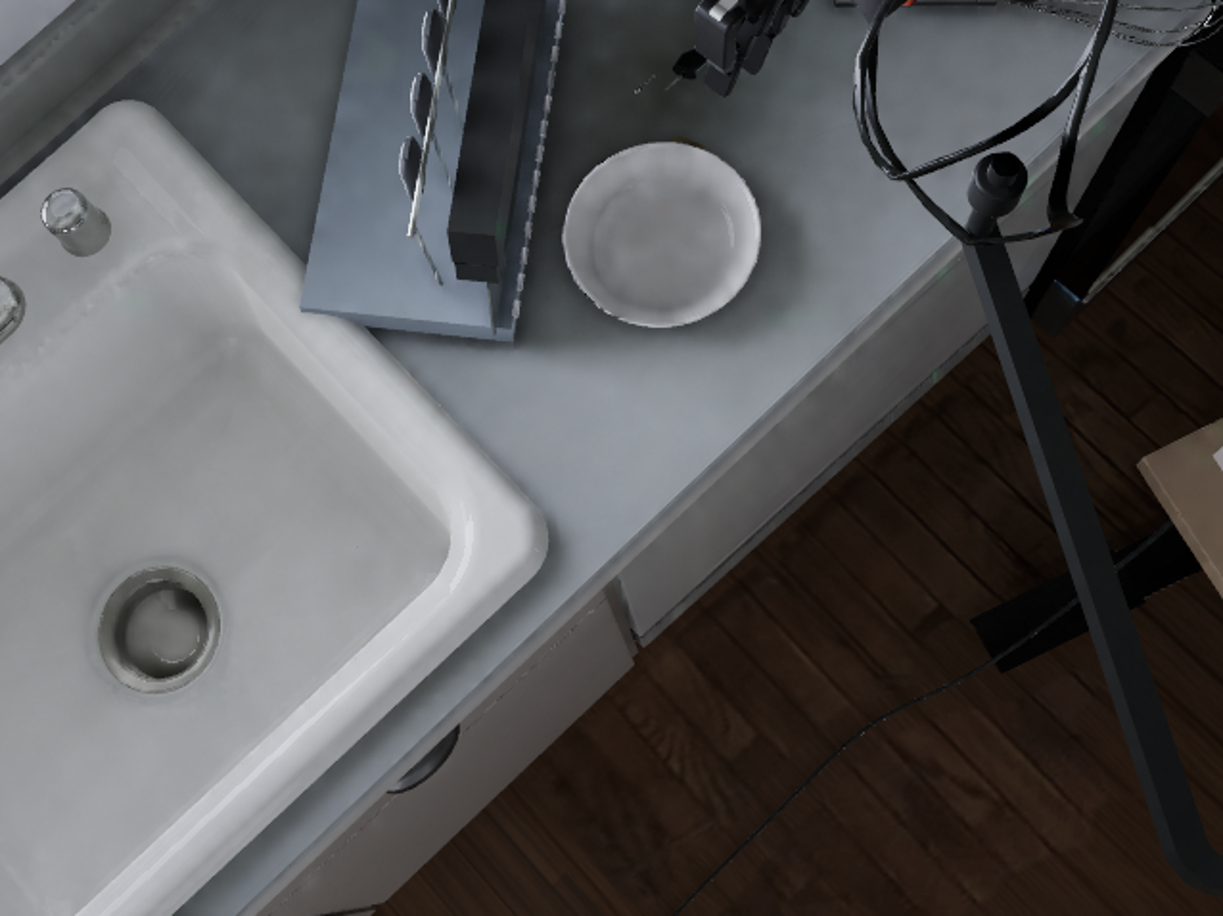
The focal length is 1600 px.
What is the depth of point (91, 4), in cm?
135.0
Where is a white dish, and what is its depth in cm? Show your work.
Location: (639, 217)
Opposite edges: (564, 234), (760, 234)
Size in pixels = 760 - 564 = 196 px
Physical size ~ 15.4 cm
Depth = focal length * physical size / size in pixels = 1600 * 15.4 / 196 = 125.7 cm
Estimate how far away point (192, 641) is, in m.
1.506
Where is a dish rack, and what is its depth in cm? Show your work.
Location: (439, 135)
Opposite edges: (345, 64), (549, 103)
Size in pixels = sqrt((549 - 345)**2 + (103 - 64)**2) = 208 px
Physical size ~ 17.8 cm
Depth = focal length * physical size / size in pixels = 1600 * 17.8 / 208 = 136.9 cm
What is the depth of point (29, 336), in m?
1.350
